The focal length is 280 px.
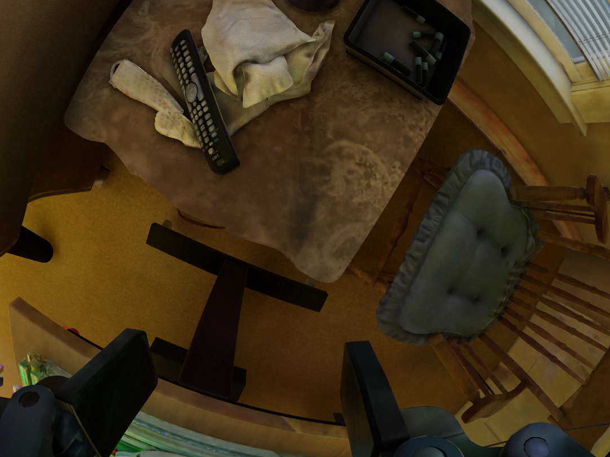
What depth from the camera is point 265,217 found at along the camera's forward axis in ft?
1.30

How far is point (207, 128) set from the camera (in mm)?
315

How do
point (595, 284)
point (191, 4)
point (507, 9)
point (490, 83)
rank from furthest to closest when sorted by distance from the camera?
point (595, 284)
point (490, 83)
point (507, 9)
point (191, 4)

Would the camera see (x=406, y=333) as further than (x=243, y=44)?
Yes

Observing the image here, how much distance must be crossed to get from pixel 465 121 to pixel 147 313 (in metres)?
1.53

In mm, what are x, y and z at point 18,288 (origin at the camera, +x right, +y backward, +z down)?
(-1430, -876, 321)

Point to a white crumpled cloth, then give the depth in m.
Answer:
[253,34], 0.275 m

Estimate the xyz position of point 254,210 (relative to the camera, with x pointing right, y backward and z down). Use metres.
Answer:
(-0.070, -0.393, -0.025)

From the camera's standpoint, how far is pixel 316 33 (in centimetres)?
33.0

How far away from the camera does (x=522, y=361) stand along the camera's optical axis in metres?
1.20

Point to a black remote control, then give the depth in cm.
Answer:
[190,71], 30.4 cm

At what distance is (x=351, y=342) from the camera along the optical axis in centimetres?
7.3

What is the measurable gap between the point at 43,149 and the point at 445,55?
27.74 inches

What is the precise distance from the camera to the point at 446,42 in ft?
1.17

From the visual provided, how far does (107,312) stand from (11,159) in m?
0.93

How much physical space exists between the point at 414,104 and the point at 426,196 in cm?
72.0

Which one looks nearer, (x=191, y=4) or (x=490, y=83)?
(x=191, y=4)

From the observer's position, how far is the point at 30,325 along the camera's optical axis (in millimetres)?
229

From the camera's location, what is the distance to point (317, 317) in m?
1.08

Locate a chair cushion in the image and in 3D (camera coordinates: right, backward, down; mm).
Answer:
(475, 238), at (403, -587, 26)

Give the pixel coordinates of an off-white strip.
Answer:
(168, 126)
